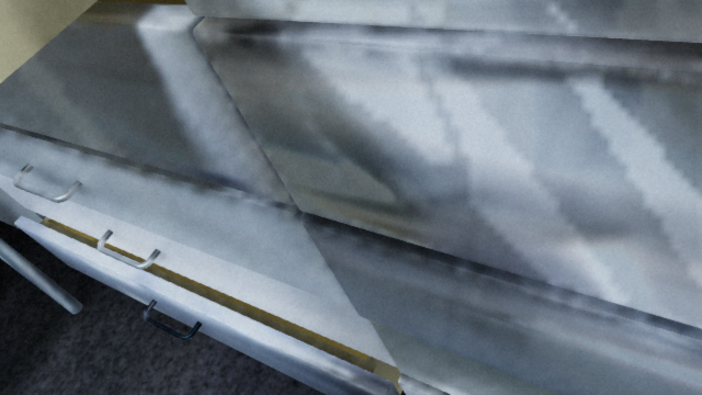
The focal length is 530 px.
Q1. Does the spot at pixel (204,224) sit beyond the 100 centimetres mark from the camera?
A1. No

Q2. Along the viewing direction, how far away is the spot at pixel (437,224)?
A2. Roughly 26.9 centimetres

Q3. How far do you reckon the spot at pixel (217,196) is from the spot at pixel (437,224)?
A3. Roughly 19.1 centimetres

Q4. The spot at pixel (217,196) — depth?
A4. Roughly 39.5 centimetres

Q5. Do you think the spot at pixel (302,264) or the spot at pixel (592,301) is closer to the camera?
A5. The spot at pixel (592,301)

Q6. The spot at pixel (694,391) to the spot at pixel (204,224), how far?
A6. Roughly 37.0 centimetres

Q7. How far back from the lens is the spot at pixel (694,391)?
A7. Roughly 26.6 centimetres

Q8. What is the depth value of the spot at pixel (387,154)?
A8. Roughly 24.2 centimetres

